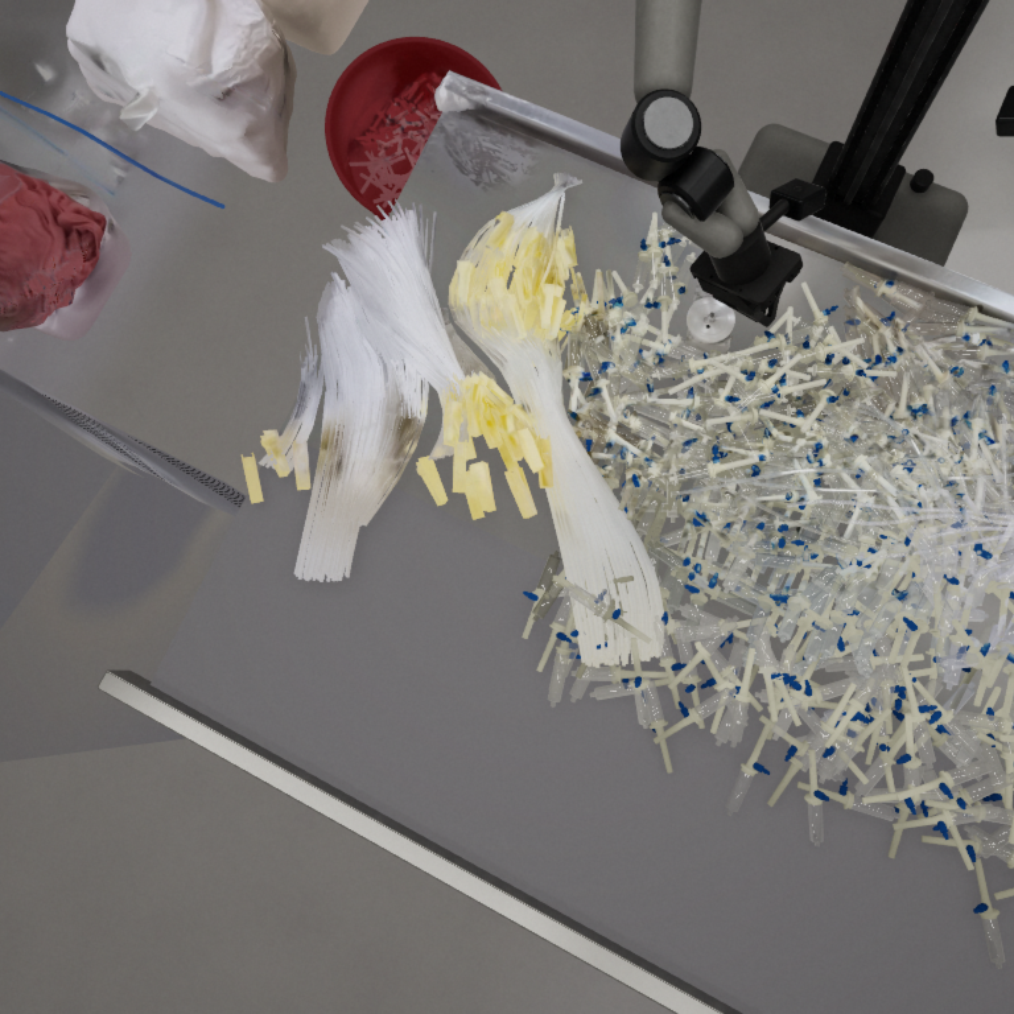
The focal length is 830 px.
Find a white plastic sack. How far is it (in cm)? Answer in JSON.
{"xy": [203, 81], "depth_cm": 163.8}
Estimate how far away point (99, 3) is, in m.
1.642
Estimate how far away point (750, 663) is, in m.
0.848
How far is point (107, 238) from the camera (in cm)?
187.6
